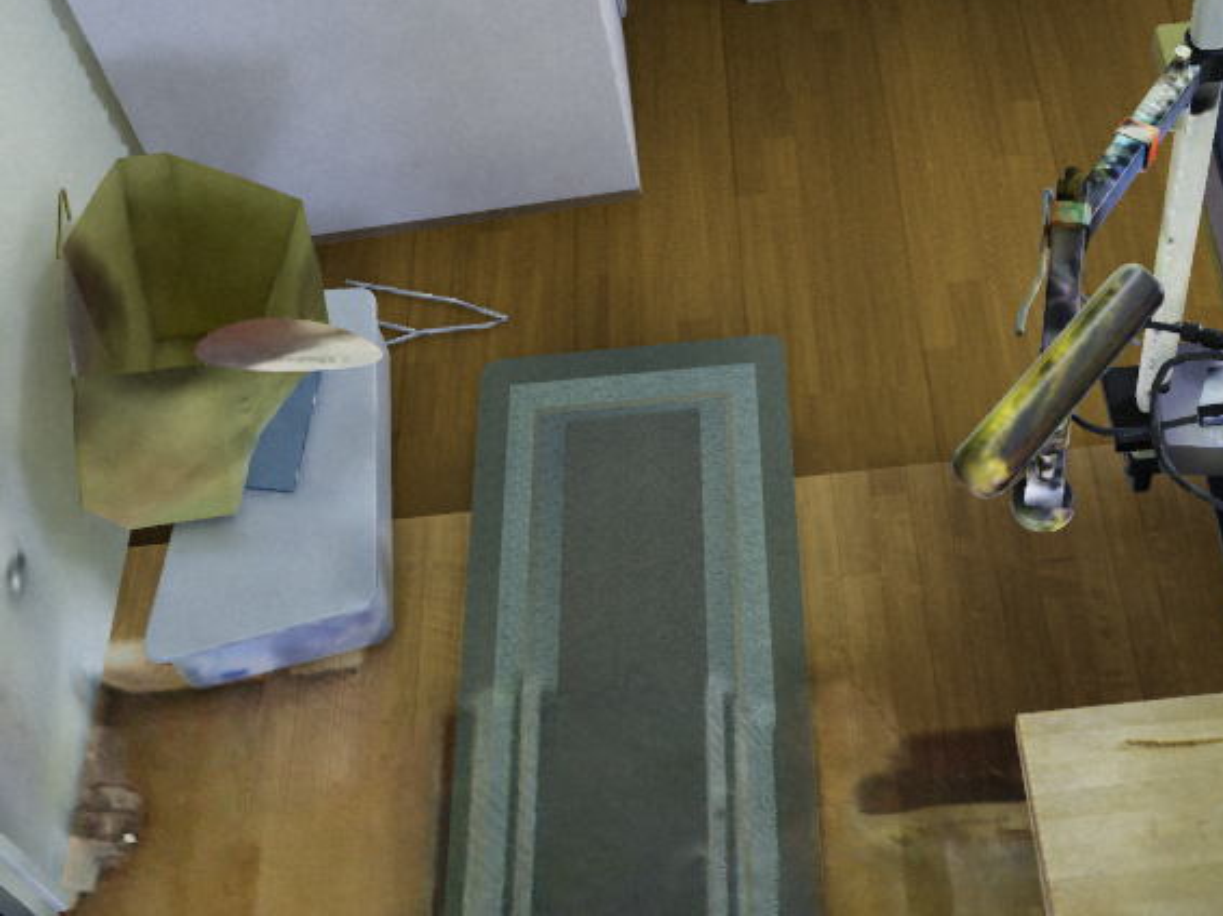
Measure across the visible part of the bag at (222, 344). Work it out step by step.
Physical size ≈ 49.3 cm
Edge pixels: (207, 166), (237, 511)
Apparent size = √((237 − 207)² + (511 − 166)²) = 346 px
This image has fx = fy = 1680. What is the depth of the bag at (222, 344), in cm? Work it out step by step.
Depth = focal length × physical size ÷ apparent size = 1680 × 49.3 ÷ 346 = 239.4 cm
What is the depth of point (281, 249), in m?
2.45
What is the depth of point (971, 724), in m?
2.33
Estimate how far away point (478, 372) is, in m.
2.76
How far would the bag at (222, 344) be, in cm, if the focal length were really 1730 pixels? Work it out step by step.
Depth = focal length × physical size ÷ apparent size = 1730 × 49.3 ÷ 346 = 246.5 cm
